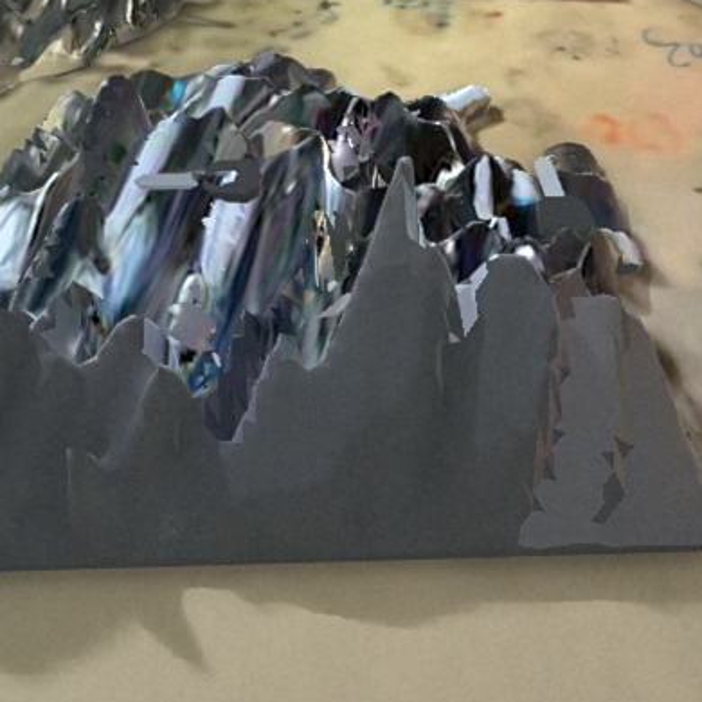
**Question:** Would you say point x=333, y=296 or point x=582, y=526 is farther from the camera?
**Answer:** Point x=333, y=296 is more distant.

**Question:** Camera distance of point x=211, y=472, in centimeters?
**Answer:** Close to 24 centimeters.

**Question:** Looking at this photo, what's the depth of point x=400, y=326, in centimeters?
**Answer:** Depth: 24 centimeters.

**Question:** Is the separation between point x=308, y=492 and the camera under 40 centimeters? True or false?
**Answer:** true

**Question:** Compute the depth of point x=371, y=456 in camera coordinates. Report lengths in centimeters.
**Answer:** 24 centimeters.

**Question:** quick q: point x=540, y=441 under 20 centimeters from the cam? True or false?
**Answer:** false

**Question:** What is the direct line distance between point x=333, y=296 and point x=540, y=441, in centimeters?
**Answer:** Just about 9 centimeters.

